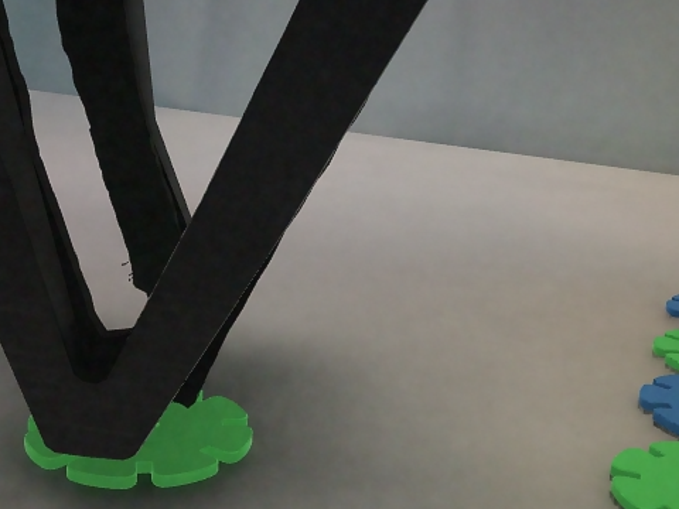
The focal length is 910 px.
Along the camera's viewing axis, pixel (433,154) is 19.0 in out.
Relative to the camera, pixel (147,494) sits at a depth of 4.8 in.
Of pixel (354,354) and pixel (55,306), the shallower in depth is pixel (55,306).
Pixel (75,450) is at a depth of 4.2 in.
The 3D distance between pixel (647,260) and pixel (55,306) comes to 8.8 in.
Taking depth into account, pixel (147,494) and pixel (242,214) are 1.9 in apart.
